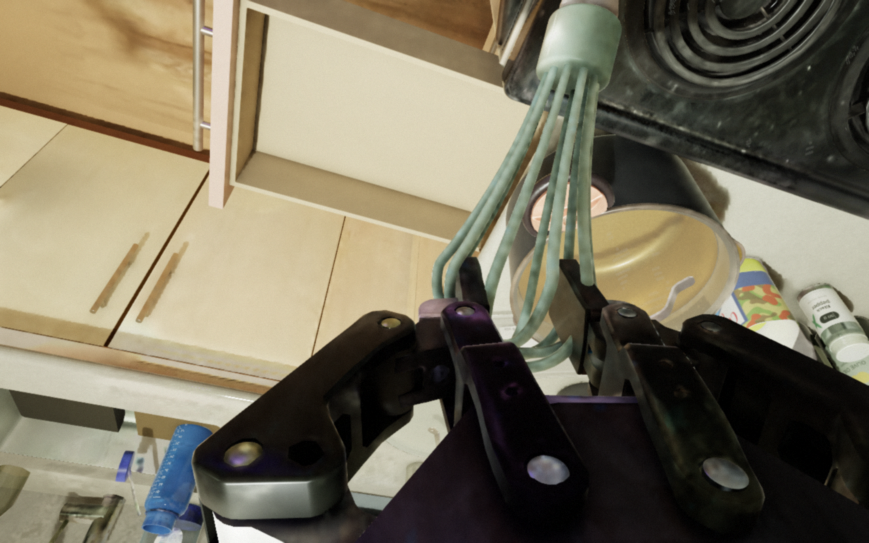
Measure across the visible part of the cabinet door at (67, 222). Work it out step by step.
Physical size ≈ 40.9 cm
Endpoints: (3, 184), (147, 270)
Size in pixels = √((147 − 3)² + (270 − 184)²) = 168 px
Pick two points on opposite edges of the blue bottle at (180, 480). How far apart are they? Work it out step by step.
Physical size ≈ 9.4 cm
Endpoints: (156, 471), (194, 486)
Size in pixels = √((194 − 156)² + (486 − 471)²) = 41 px
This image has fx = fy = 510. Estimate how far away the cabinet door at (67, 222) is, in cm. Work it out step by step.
Depth = focal length × physical size ÷ size in pixels = 510 × 40.9 ÷ 168 = 124.2 cm
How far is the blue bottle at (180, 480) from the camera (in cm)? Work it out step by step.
Depth = focal length × physical size ÷ size in pixels = 510 × 9.4 ÷ 41 = 116.9 cm
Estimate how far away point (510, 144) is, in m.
0.722
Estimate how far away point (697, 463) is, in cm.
7.7
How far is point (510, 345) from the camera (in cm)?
10.5
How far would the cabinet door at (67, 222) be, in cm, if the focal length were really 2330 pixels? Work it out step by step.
Depth = focal length × physical size ÷ size in pixels = 2330 × 40.9 ÷ 168 = 567.2 cm
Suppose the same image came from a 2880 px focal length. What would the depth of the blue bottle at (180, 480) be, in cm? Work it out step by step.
Depth = focal length × physical size ÷ size in pixels = 2880 × 9.4 ÷ 41 = 660.3 cm
